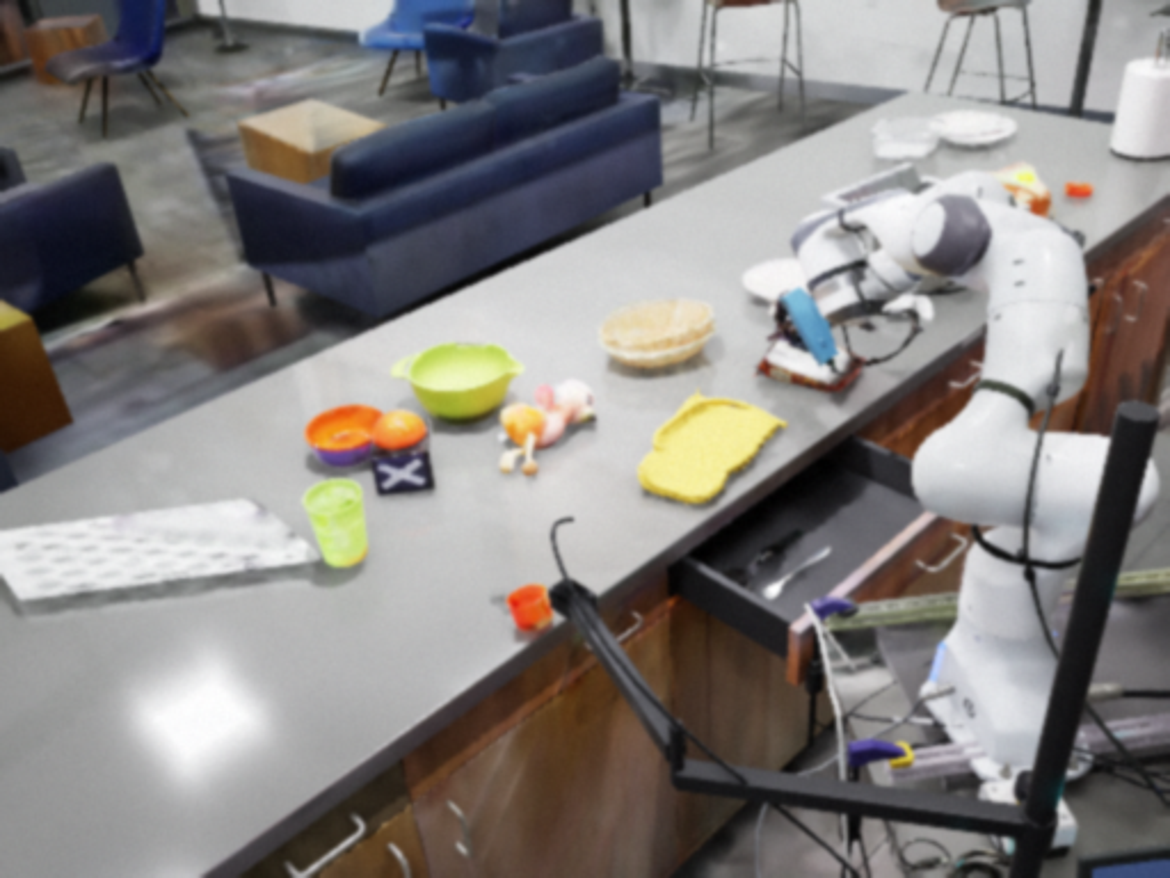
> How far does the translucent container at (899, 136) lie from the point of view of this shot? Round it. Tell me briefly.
It's 285 cm away.
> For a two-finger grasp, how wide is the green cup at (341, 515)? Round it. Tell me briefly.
7 cm wide.
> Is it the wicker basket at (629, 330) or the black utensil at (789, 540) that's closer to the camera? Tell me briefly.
The black utensil is closest.
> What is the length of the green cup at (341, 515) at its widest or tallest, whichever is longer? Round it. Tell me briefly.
It comes to about 13 cm.
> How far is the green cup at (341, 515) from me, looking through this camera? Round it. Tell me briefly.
It's about 155 cm away.
